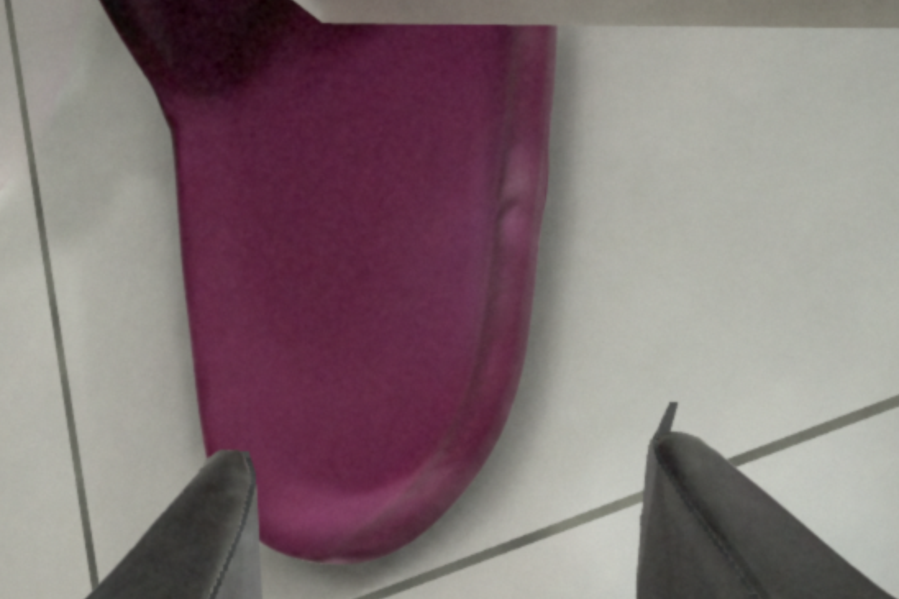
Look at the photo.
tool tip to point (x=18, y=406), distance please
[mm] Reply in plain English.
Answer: About 234 millimetres straight-line.
